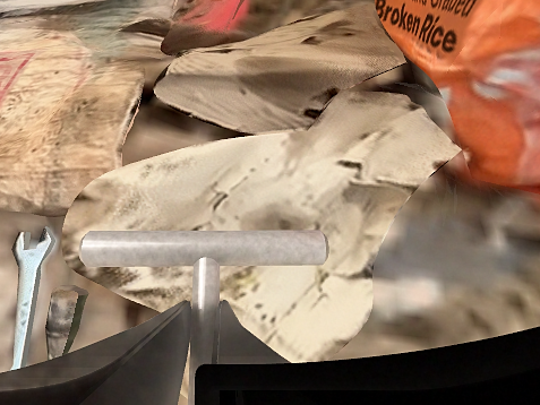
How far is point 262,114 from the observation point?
0.227m

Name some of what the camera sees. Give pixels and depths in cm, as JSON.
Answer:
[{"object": "small red packaging", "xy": [215, 15], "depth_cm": 32.7}, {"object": "torn cardboard", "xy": [302, 62], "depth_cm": 23.5}, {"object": "silver open-end spanner", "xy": [32, 273], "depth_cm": 20.2}]

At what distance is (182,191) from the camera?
0.199 meters

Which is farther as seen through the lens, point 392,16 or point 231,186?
point 392,16

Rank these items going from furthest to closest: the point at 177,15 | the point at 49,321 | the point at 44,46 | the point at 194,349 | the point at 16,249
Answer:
the point at 177,15 > the point at 44,46 > the point at 16,249 > the point at 49,321 > the point at 194,349

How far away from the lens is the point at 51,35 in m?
0.293

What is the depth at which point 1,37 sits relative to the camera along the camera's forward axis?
287mm

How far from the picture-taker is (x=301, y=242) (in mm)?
123

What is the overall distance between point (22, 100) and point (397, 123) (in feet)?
0.999

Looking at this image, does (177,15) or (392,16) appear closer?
(392,16)

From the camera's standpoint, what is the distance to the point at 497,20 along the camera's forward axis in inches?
7.26

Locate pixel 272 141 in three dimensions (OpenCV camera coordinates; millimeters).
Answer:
(0, -43, 213)

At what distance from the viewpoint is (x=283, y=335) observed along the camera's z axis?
0.596 ft

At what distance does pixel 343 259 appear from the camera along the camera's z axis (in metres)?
0.203

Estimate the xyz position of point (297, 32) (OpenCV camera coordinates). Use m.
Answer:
(0.024, -0.164, 0.291)

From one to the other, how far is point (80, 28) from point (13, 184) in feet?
0.709

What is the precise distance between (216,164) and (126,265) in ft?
0.358

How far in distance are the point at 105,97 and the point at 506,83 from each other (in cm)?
27.1
